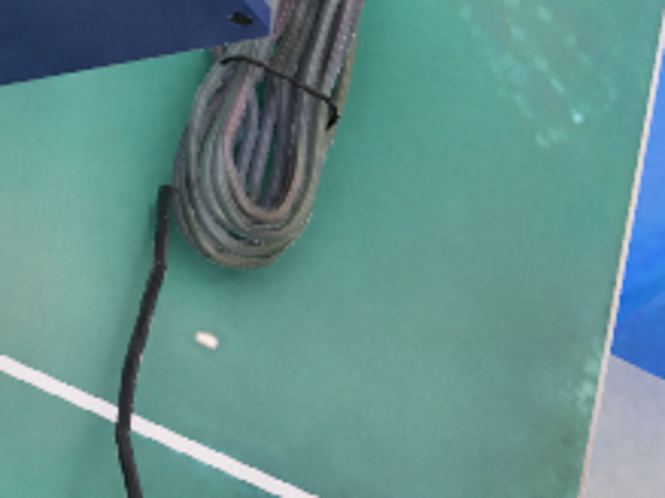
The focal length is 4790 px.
Measured from the camera, the farther of pixel (314, 98) and pixel (630, 353) is pixel (630, 353).
From the viewpoint of this photo, pixel (283, 92) is 1.24 m away.
The distance between the lens and pixel (174, 34) is 1.05 m.
Pixel (156, 220) appears at a camera distance of 1.20 m.
distance from pixel (314, 98) to pixel (630, 353) is roughly 0.72 m
The distance from pixel (174, 34) to pixel (156, 220) is 0.15 m.
